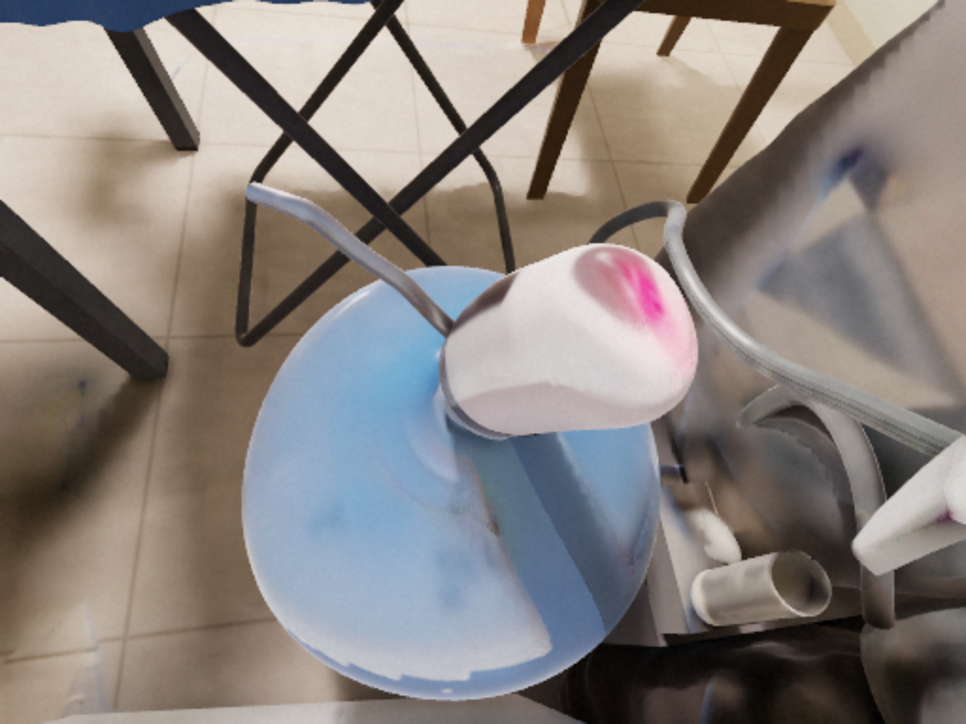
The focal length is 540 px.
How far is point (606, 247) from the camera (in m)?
0.177
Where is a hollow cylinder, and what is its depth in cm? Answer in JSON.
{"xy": [736, 587], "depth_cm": 37.2}
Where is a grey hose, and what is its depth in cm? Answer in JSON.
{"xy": [829, 394], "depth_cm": 27.1}
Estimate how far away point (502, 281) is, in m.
0.202
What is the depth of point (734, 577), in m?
0.378
